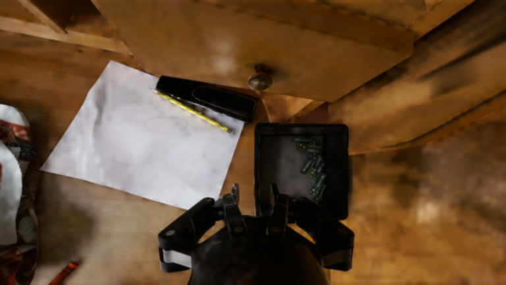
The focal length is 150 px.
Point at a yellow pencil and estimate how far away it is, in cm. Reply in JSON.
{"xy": [186, 107], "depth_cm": 29.5}
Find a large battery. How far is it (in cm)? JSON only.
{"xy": [312, 160], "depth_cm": 29.7}
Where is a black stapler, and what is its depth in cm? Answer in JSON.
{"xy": [248, 103], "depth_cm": 29.6}
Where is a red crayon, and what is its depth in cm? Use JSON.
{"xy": [60, 276], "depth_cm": 22.1}
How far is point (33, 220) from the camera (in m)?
0.23
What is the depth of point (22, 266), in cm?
21.7
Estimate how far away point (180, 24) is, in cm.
9.6
